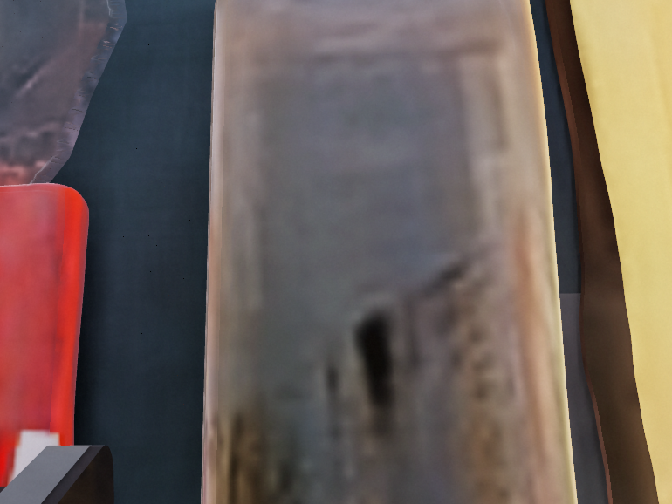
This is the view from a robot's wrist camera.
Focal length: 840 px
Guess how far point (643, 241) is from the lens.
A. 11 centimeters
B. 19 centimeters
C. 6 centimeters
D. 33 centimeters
B
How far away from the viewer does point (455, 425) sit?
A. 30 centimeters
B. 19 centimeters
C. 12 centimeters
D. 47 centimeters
C
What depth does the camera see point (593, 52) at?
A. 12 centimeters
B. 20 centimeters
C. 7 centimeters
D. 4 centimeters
B
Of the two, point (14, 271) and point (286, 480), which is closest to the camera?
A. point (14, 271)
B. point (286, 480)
B
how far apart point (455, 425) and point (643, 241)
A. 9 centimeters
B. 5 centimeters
A
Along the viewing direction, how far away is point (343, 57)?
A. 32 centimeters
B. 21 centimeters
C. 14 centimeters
C
